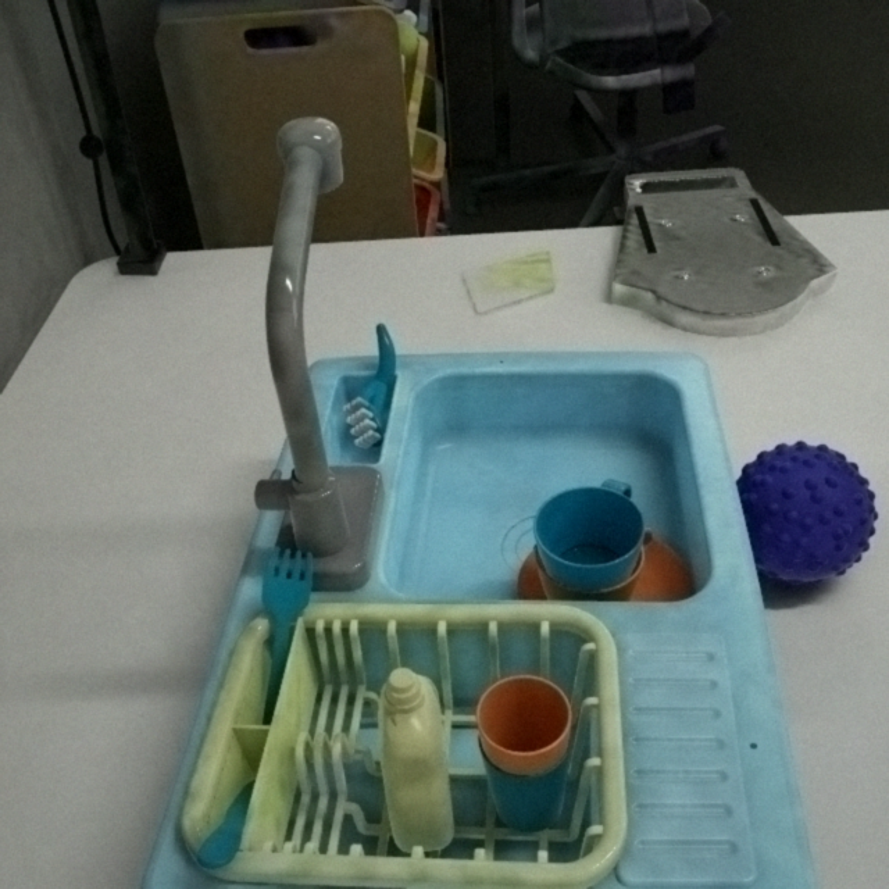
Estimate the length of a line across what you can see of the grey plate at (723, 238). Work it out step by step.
Physical span ≈ 17.9 cm
Opposite edges: (618, 251), (823, 254)
Span in pixels = sqrt((823 - 618)^2 + (254 - 251)^2) = 205 px
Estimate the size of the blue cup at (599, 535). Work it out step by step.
Physical span ≈ 5.8 cm
Opposite edges: (539, 550), (644, 525)
Span in pixels = sqrt((644 - 539)^2 + (550 - 525)^2) = 108 px
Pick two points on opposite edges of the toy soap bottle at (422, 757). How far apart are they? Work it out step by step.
Physical span ≈ 2.8 cm
Opposite edges: (380, 763), (447, 755)
Span in pixels = sqrt((447 - 380)^2 + (763 - 755)^2) = 67 px
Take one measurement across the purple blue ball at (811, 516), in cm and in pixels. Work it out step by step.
Physical span ≈ 8.2 cm
Opposite edges: (794, 443), (825, 577)
Span in pixels = sqrt((825 - 794)^2 + (577 - 443)^2) = 138 px
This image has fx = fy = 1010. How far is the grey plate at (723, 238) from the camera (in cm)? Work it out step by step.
Depth = focal length * physical span / span in pixels = 1010 * 17.9 / 205 = 88.2 cm
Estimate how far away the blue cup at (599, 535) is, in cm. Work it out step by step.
Depth = focal length * physical span / span in pixels = 1010 * 5.8 / 108 = 54.2 cm
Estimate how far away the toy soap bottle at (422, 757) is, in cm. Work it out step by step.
Depth = focal length * physical span / span in pixels = 1010 * 2.8 / 67 = 42.2 cm
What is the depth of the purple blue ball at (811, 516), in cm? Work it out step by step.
Depth = focal length * physical span / span in pixels = 1010 * 8.2 / 138 = 60.0 cm
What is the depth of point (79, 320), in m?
0.941
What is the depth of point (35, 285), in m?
0.931
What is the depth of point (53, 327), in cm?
93.5
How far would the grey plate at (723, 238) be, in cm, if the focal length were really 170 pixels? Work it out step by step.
Depth = focal length * physical span / span in pixels = 170 * 17.9 / 205 = 14.8 cm
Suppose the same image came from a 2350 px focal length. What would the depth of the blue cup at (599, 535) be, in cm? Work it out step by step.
Depth = focal length * physical span / span in pixels = 2350 * 5.8 / 108 = 126.2 cm
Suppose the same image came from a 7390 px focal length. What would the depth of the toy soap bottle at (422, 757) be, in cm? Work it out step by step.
Depth = focal length * physical span / span in pixels = 7390 * 2.8 / 67 = 308.8 cm
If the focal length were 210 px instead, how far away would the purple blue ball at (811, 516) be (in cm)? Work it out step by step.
Depth = focal length * physical span / span in pixels = 210 * 8.2 / 138 = 12.5 cm
